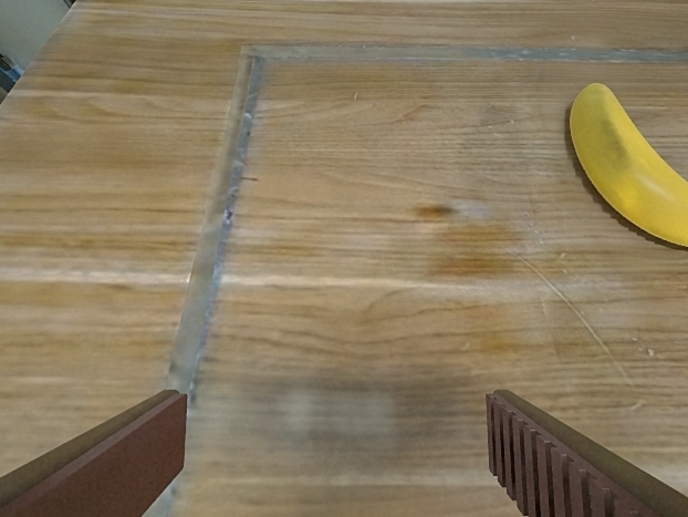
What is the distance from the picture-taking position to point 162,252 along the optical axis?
19.5 centimetres

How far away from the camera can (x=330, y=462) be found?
150 mm

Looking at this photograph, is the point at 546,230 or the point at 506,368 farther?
the point at 546,230

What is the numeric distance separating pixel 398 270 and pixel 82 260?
21.7 centimetres

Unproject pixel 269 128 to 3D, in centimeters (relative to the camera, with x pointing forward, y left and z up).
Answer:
(24.0, 6.4, 11.3)

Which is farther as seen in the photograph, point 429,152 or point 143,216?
point 429,152

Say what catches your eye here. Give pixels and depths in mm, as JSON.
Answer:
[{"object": "yellow banana", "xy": [669, 195], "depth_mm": 175}]

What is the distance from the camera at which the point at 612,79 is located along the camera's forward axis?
266 millimetres

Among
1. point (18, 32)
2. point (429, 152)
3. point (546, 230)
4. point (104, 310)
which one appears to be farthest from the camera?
point (18, 32)

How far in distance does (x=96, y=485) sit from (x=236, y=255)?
0.15 m

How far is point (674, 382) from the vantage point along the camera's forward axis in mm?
164

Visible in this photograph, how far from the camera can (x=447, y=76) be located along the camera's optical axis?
0.27 meters

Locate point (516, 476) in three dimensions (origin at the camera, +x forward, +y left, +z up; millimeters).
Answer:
(62, -38, -48)

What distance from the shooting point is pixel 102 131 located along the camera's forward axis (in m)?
0.24

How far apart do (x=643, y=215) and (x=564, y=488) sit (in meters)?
0.23

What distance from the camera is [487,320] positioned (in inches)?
7.00

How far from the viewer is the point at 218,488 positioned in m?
0.15

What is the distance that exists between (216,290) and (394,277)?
11.9 centimetres
